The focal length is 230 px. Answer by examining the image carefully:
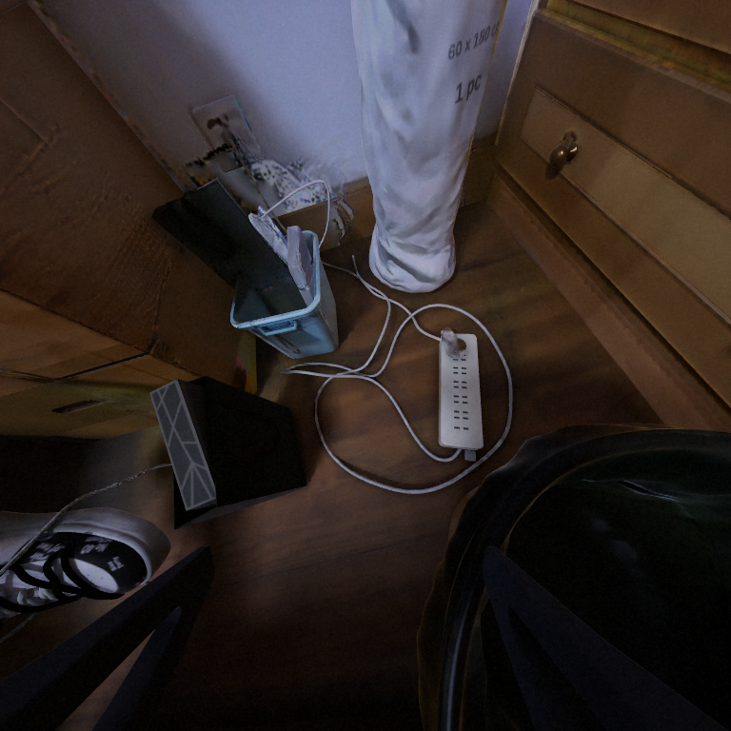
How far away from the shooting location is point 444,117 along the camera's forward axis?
0.26m

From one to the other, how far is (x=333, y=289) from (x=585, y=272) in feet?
1.65

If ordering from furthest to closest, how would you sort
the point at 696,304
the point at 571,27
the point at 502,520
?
the point at 571,27
the point at 696,304
the point at 502,520

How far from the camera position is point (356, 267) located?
59.8cm

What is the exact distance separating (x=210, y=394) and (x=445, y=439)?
1.135 ft

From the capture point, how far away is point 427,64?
229mm

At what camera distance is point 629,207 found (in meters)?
0.31

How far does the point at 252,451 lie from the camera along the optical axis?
30.9 centimetres

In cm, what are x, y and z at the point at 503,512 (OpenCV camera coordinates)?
(7.1, 7.6, 11.9)

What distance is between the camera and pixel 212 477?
23.7 cm

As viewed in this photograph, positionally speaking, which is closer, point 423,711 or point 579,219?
point 423,711

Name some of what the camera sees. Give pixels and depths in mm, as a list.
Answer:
- dark gift bag (256, 444): 324 mm
- white power strip (458, 385): 410 mm
- tall white wrapped roll (415, 217): 374 mm

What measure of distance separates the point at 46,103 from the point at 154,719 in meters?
0.80

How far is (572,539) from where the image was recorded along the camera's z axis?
262 mm

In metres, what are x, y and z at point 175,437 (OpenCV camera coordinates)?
(-0.202, 0.076, 0.244)

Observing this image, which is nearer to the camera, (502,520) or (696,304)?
(502,520)

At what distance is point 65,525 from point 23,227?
30.1 cm

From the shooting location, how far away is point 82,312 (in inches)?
9.32
